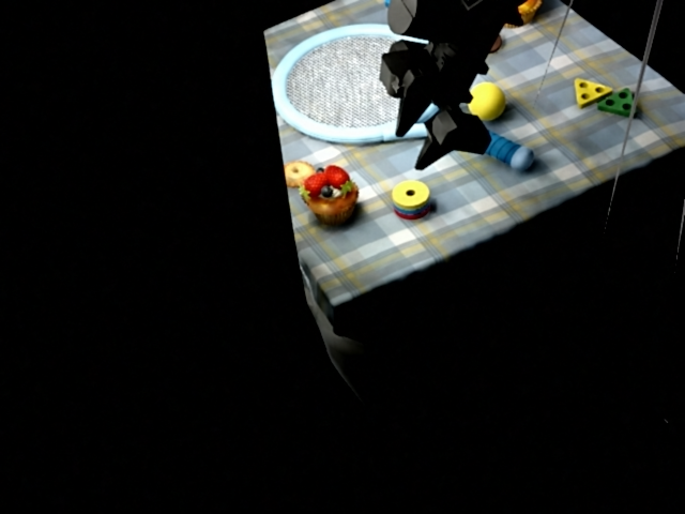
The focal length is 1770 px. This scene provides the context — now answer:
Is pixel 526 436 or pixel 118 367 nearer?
pixel 526 436

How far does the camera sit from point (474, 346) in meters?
2.845

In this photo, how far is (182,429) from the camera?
2.861m

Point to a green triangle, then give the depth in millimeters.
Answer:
[621,105], 2215 millimeters

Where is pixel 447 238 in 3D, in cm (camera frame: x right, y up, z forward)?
(12.4, 2.2, 208.5)

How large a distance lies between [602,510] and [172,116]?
123.9 centimetres

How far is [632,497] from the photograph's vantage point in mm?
2722

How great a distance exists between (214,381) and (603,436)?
0.650 metres

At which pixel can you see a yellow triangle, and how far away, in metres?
(584,92), 2.238 metres

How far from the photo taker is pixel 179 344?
1.972m

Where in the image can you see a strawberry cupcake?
(330,198)

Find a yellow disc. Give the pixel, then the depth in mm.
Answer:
[400,202], 2098 mm

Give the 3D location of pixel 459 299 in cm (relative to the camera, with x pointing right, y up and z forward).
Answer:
(14.0, -5.1, 211.7)

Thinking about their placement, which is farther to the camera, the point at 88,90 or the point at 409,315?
the point at 409,315

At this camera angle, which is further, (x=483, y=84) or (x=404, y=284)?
(x=483, y=84)

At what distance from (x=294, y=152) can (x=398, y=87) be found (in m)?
0.271

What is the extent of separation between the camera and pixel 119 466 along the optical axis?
2.845 meters

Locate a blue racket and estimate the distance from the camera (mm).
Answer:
[288,107], 2249 mm

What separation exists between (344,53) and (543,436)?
2.469 feet

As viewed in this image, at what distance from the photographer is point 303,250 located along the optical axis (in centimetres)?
209.0

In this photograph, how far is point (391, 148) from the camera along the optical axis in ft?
7.236

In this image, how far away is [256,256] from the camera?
1859 mm
